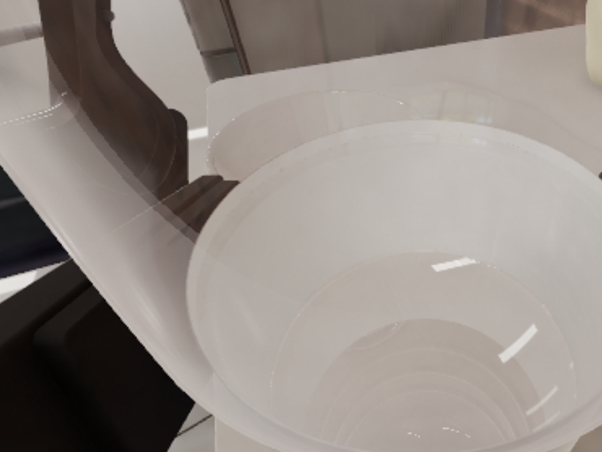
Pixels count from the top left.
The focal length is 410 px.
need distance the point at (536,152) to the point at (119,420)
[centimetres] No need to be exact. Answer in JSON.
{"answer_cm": 7}

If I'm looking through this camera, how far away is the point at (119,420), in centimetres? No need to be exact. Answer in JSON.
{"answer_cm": 5}

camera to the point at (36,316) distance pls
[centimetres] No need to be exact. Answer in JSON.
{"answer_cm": 5}

